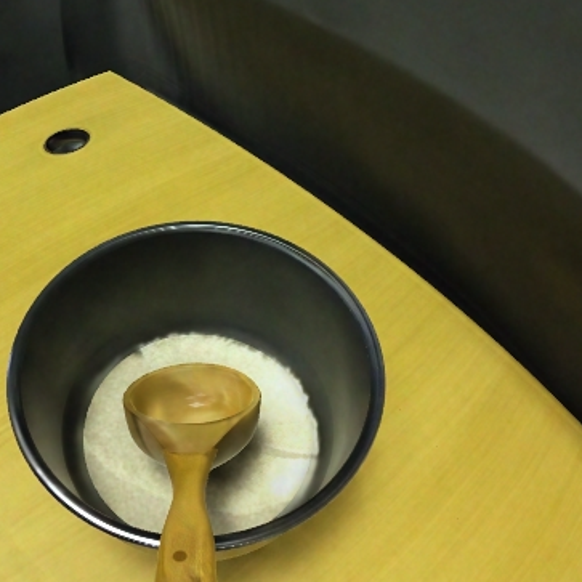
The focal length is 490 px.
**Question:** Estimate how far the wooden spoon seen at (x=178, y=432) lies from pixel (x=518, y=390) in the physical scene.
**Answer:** 11.9 inches

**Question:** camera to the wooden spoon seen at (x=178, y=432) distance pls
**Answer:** 9.5 inches

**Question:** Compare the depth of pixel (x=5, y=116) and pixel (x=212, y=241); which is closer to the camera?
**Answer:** Pixel (x=212, y=241)

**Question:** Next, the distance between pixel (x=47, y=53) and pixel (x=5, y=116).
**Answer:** 10.5 inches

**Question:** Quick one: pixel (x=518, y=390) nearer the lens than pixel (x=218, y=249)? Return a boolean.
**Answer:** False

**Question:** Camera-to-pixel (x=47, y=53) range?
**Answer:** 29.5 inches

